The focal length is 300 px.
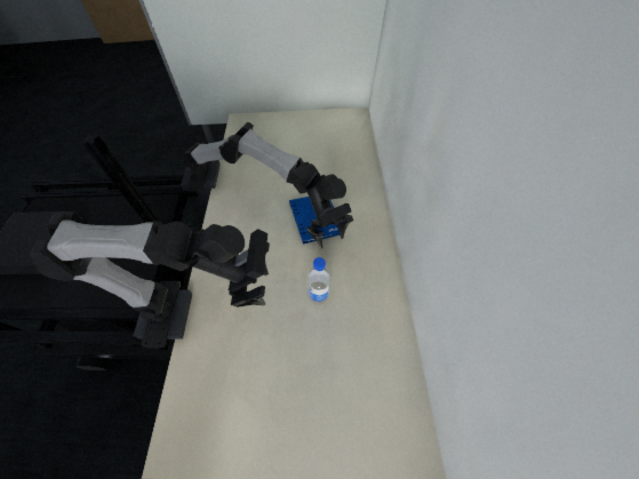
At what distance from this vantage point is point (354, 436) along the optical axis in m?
0.780

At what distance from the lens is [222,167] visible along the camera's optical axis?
123.9 cm

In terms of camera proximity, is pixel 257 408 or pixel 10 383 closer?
pixel 257 408

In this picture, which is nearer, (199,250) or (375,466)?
(199,250)

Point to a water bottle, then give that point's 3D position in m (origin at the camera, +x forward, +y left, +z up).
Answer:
(319,281), at (0.796, 0.005, -0.107)

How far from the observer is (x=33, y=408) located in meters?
1.387

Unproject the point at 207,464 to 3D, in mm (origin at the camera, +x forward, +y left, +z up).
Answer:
(731, 271, -532)

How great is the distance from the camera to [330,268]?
1007 millimetres

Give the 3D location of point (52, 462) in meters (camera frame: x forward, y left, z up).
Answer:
(1.293, 1.211, -1.006)

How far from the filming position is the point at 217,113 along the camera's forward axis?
4.705ft

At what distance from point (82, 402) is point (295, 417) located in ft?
4.341

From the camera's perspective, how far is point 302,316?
0.922m

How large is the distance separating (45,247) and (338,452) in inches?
30.23

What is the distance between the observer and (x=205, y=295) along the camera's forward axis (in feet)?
3.090

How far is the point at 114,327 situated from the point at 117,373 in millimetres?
373

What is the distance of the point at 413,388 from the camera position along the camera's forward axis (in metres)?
0.841

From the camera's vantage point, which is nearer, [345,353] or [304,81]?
[345,353]

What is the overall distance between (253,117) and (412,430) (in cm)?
135.4
